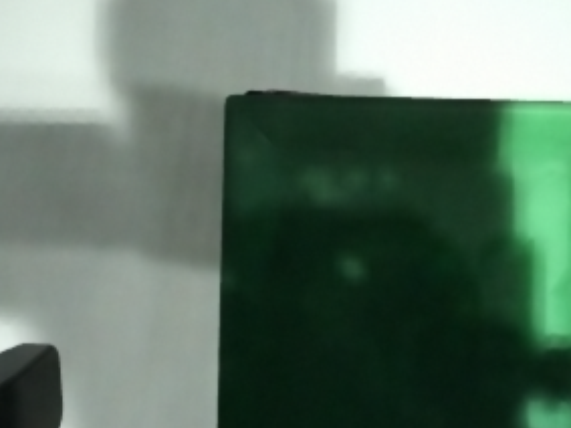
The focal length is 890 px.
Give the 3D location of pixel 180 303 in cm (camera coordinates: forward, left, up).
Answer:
(33.4, 3.9, -3.3)

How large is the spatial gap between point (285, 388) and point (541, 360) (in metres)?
0.035

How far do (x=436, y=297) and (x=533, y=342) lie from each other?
0.015 meters

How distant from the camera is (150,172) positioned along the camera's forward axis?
0.334 m

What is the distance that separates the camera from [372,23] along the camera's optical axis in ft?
1.080

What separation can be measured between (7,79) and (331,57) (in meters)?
0.121

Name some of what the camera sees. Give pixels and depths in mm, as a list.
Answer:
- green block [416,267]: 117 mm

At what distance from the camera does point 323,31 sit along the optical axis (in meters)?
0.330

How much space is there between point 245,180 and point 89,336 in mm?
235

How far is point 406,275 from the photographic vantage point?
0.382 ft

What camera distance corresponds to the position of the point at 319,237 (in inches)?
4.69

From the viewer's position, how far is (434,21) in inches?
12.92

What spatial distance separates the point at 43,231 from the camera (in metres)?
0.336

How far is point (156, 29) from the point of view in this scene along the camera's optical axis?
0.333 meters

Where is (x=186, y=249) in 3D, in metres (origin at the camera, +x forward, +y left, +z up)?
(0.333, 0.037, -0.013)
